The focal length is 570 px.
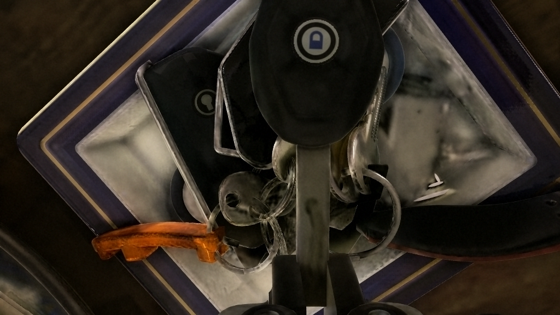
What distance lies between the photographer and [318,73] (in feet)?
0.444

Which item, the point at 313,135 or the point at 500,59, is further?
the point at 500,59

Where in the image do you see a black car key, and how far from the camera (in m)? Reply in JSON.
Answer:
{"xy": [307, 85], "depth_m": 0.135}

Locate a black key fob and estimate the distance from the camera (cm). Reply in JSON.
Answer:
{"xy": [255, 197], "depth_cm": 18.1}

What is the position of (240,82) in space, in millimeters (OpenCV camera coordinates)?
(-13, -24, 181)

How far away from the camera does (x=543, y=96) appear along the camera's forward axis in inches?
7.36

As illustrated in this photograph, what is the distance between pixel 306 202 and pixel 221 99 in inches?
2.30

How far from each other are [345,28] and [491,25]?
0.071m

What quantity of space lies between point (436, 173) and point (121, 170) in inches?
4.82

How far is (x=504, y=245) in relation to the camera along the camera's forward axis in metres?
0.182

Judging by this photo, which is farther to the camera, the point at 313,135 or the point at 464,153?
the point at 464,153

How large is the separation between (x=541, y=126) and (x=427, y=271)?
2.54 inches

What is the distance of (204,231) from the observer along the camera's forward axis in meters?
0.188

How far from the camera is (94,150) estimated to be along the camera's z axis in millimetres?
219

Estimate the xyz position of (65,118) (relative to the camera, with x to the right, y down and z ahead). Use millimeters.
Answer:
(-79, -14, 209)

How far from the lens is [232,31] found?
0.207 metres

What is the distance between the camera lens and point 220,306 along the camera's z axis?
0.744 ft

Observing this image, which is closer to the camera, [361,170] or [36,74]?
[361,170]

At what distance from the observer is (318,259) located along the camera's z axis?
0.141m
